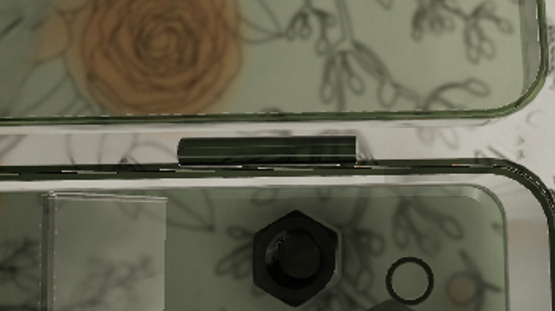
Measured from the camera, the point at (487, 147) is 168 millimeters away.
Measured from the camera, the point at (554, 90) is 166 millimeters away.
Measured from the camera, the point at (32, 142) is 185 millimeters away.
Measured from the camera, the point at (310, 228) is 161 millimeters away.
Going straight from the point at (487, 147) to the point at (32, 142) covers 103 millimeters.
